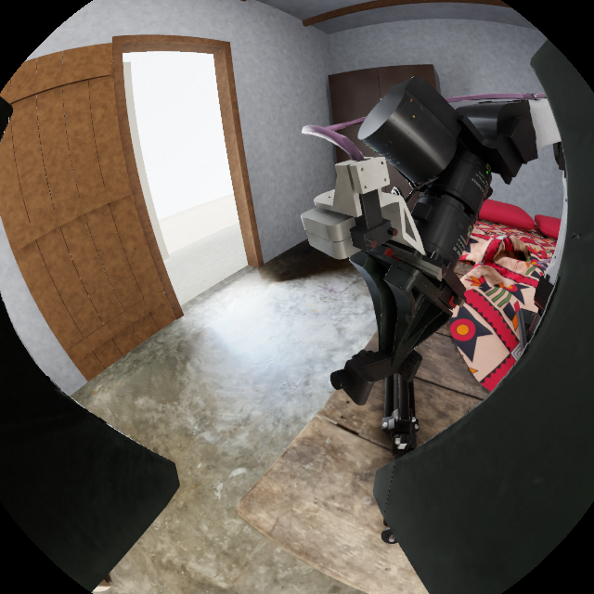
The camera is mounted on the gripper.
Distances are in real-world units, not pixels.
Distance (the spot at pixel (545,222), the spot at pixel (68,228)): 256.7 cm.
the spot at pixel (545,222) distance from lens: 85.9 cm.
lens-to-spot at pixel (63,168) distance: 71.5 cm.
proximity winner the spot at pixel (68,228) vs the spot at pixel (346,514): The spot at pixel (346,514).
